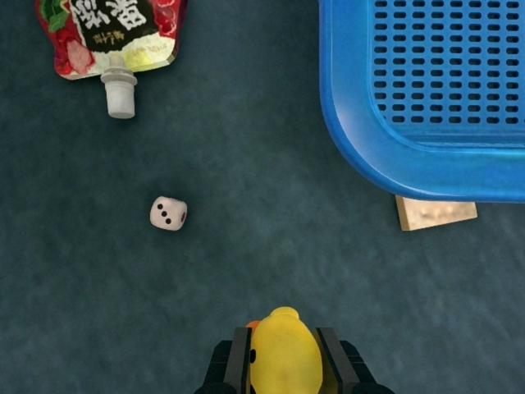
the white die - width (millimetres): 21
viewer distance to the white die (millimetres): 180
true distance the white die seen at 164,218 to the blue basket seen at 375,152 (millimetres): 129
